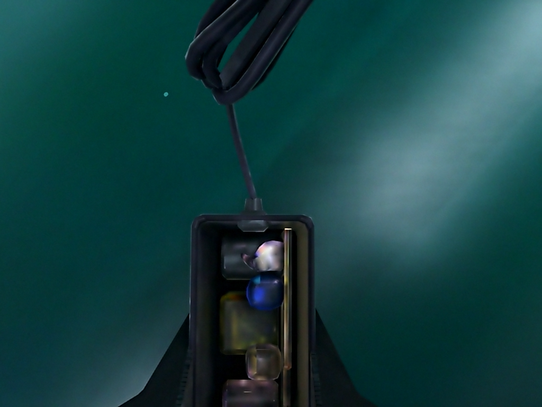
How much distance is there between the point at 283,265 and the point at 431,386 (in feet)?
0.28

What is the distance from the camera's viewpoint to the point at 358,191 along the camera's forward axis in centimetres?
16.8

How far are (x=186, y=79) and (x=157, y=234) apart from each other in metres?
0.05

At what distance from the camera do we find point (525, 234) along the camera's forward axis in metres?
0.17

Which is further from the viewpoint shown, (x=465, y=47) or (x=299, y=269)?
(x=465, y=47)

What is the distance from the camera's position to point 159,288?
0.542ft

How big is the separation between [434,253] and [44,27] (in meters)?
0.15

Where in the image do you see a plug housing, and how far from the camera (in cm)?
(265, 305), 11.1 cm

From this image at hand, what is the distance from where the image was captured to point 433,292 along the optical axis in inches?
6.51

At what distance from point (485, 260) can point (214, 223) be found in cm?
10.0

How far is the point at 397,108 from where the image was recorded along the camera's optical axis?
6.73 inches

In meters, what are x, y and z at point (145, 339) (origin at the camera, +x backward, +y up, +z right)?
(-0.164, -0.044, -0.041)

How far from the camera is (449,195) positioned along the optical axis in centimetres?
16.8

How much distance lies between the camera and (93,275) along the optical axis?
0.17 meters

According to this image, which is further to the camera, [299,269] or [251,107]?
[251,107]

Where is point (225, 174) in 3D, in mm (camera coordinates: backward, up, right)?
(-169, 10, -15)

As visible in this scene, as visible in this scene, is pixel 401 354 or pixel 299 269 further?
pixel 401 354

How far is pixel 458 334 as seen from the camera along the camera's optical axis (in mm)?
164
